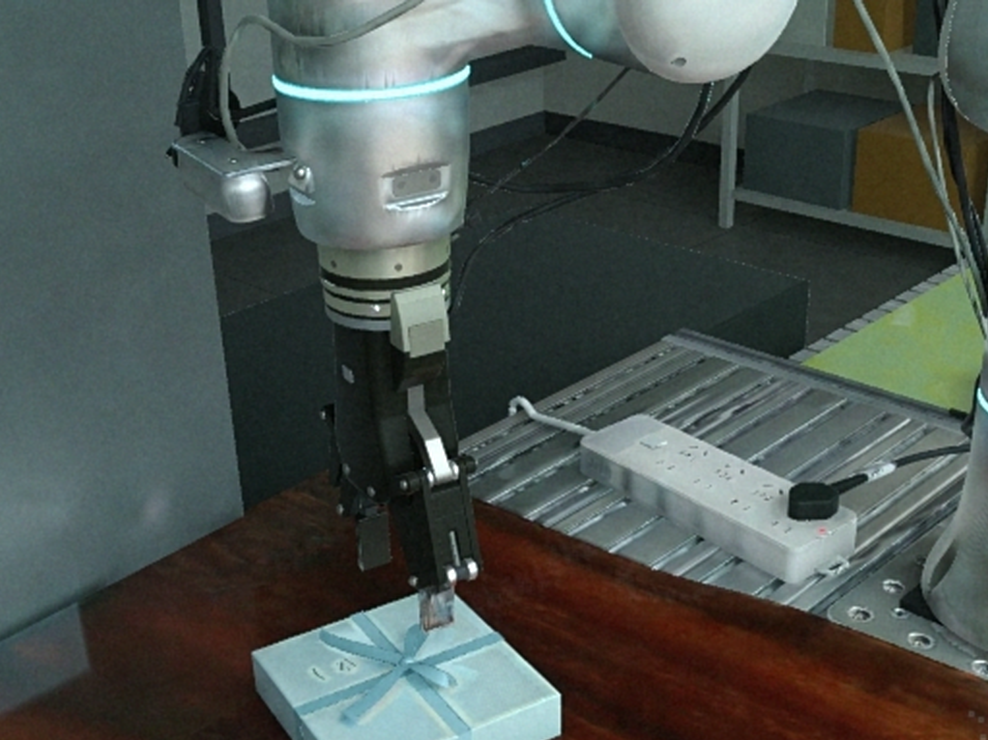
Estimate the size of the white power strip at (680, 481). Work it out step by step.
Physical size ≈ 24.2 cm
Edges: (584, 436), (844, 558)
Apparent size = √((844 − 584)² + (558 − 436)²) = 287 px
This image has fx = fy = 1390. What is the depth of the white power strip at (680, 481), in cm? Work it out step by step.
Depth = focal length × physical size ÷ apparent size = 1390 × 24.2 ÷ 287 = 117.2 cm
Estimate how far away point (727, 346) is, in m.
1.42
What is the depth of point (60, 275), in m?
0.97
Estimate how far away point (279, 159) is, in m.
0.70
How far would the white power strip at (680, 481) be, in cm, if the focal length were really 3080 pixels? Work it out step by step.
Depth = focal length × physical size ÷ apparent size = 3080 × 24.2 ÷ 287 = 259.7 cm
